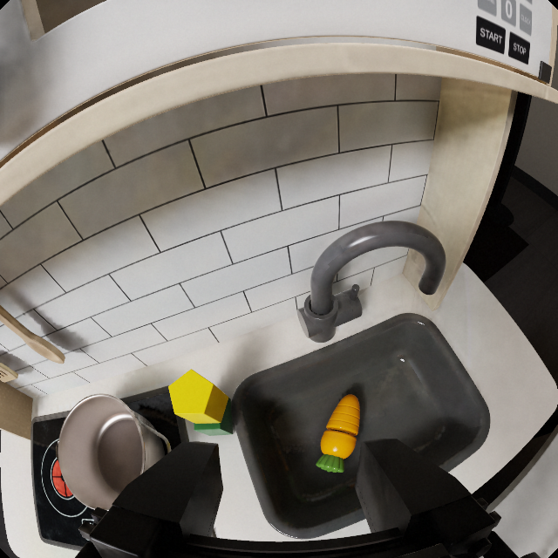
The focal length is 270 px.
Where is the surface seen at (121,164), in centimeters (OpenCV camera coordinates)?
(-9.7, -7.0, 13.4)

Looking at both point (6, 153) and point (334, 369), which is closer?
point (6, 153)

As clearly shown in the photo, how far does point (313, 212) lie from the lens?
21.2 centimetres

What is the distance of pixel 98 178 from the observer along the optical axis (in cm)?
13.3

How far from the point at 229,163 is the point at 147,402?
26.4 centimetres

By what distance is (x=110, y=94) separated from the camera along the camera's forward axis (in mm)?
104

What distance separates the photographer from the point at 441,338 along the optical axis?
0.838 feet

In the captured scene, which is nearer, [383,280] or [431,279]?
[431,279]

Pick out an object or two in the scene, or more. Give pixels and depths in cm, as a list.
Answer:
- yellow block (190, 389): 19.0 cm
- tap lever (356, 307): 26.4 cm
- tap spout (347, 251): 19.2 cm
- green block (217, 431): 21.1 cm
- wooden spoon (51, 349): 18.2 cm

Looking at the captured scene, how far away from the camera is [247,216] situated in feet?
0.64

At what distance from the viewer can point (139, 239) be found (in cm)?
17.6

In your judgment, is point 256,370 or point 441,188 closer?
point 441,188

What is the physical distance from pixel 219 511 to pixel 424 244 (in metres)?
0.30

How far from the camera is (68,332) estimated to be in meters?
0.21

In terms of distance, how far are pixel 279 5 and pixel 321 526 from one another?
1.006ft

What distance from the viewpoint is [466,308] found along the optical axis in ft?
0.91

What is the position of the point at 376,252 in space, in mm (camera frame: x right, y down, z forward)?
(106, -29, 277)

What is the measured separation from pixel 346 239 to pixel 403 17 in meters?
0.15
